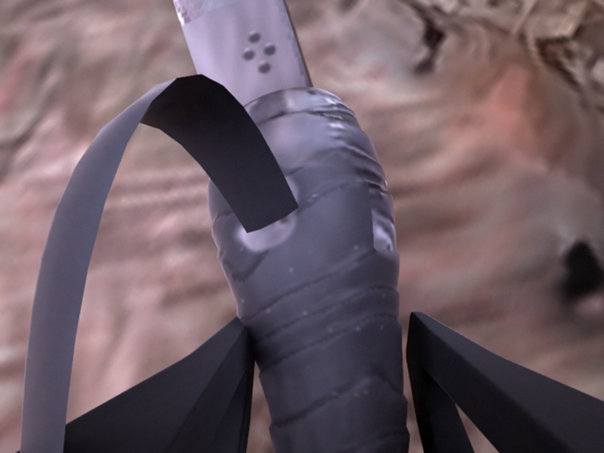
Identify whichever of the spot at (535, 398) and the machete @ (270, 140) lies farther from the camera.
machete @ (270, 140)
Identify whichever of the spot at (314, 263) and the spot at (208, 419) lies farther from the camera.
spot at (314, 263)
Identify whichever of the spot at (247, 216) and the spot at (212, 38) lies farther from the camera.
spot at (212, 38)
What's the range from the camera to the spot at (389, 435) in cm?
8.9
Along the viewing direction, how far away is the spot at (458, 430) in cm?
9.7
